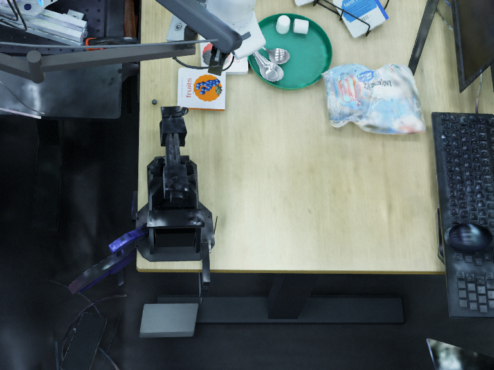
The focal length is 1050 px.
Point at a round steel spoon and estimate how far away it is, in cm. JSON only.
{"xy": [280, 55], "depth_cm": 225.4}
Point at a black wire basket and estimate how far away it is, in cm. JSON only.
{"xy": [316, 1], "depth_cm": 231.9}
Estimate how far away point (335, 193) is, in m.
2.15
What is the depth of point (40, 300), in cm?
277.4
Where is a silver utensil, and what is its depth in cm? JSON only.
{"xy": [267, 73], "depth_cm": 223.5}
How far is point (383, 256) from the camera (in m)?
2.10
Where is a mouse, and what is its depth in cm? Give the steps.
Location: (469, 235)
Edge pixels: (468, 223), (468, 252)
Size in the image = 252 - 223 = 29 px
True size ≈ 5.7 cm
Distance from the camera = focal length × true size / size in the image = 1050 × 5.7 / 29 = 206.4 cm
